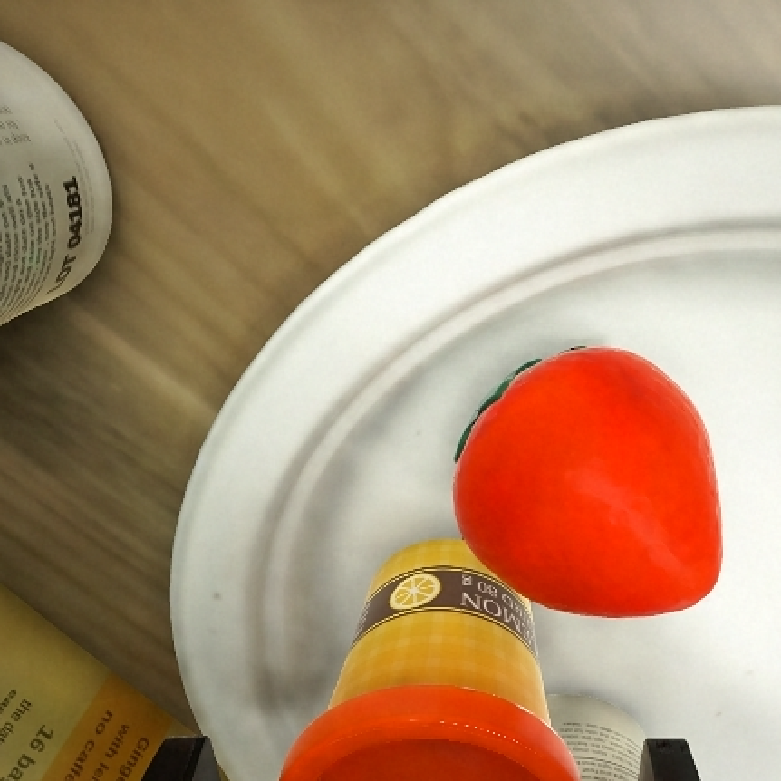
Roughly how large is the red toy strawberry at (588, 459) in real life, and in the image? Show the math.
True size ≈ 4.3 cm
Endpoints: (588, 347), (588, 615)
Apparent size = 615 - 347 = 268 px
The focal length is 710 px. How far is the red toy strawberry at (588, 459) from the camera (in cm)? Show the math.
Depth = focal length · true size / apparent size = 710 · 4.3 / 268 = 11.4 cm
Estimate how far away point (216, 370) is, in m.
0.141
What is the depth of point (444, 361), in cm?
13.6
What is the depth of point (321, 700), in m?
0.169
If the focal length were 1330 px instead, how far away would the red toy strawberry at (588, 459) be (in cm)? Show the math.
Depth = focal length · true size / apparent size = 1330 · 4.3 / 268 = 21.3 cm
